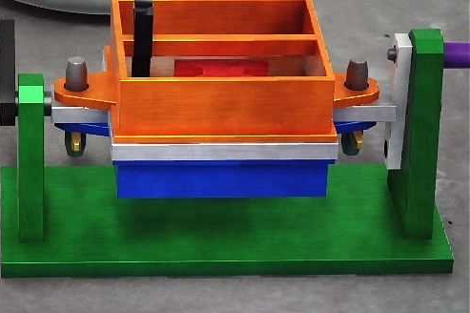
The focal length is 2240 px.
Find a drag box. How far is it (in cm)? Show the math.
Pixel: (206, 184)
Opposite edges: (115, 179), (326, 178)
Size in the image = sqrt((326 - 115)^2 + (179 - 178)^2) = 211 px
Actual size ≈ 11.5 cm
Depth = focal length * actual size / size in the image = 2240 * 11.5 / 211 = 122.1 cm
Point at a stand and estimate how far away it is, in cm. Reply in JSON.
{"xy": [364, 239], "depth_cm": 126.4}
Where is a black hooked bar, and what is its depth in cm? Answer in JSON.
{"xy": [138, 31], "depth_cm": 121.3}
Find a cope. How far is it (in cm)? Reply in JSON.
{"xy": [288, 104], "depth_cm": 119.3}
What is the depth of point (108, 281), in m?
1.239
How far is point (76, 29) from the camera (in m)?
1.498
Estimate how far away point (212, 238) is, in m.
1.259
